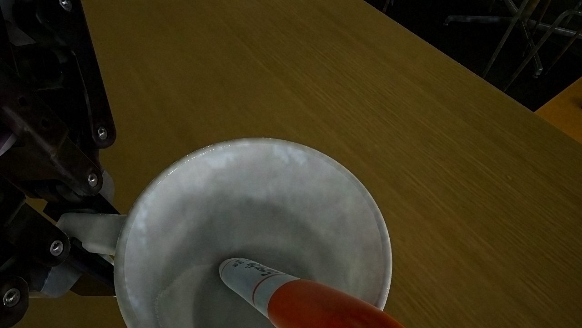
Prompt: is the chair at (538, 47) more distant from the lens than pixel (180, 124)
1: Yes 2: No
Response: 1: Yes

Prompt: Range to pixel (142, 4)?
1: 45.6 inches 2: 17.3 inches 3: 28.0 inches 4: 10.6 inches
Response: 2: 17.3 inches

Prompt: How far is pixel (462, 116) from me, looking through this camera?
1: 14.1 inches 2: 29.4 inches
Response: 1: 14.1 inches

Prompt: Length of the straight line joining the chair at (538, 47) and pixel (364, 92)?
1: 46.5 inches 2: 408.1 inches 3: 197.8 inches 4: 95.9 inches
Response: 1: 46.5 inches

Prompt: From where this photo was taken, how far away is pixel (533, 32)?
1: 125.7 inches 2: 64.4 inches 3: 245.1 inches
Response: 2: 64.4 inches

